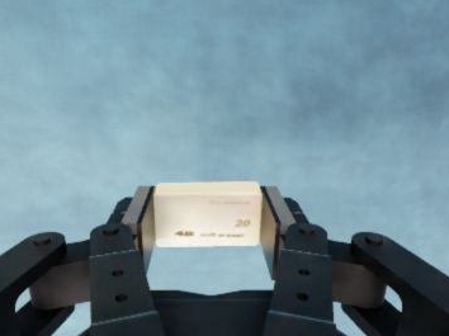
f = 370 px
How about the small cream eraser block @ 198,223, does it exceed 6 cm across? Answer yes or no.
No.
how far away is the small cream eraser block @ 198,223 from the camera in this shot
(Unit: cm) Just the number.
15.0
From the image, estimate how long the small cream eraser block @ 198,223 really is. (Unit: cm) Just the number.
4.3
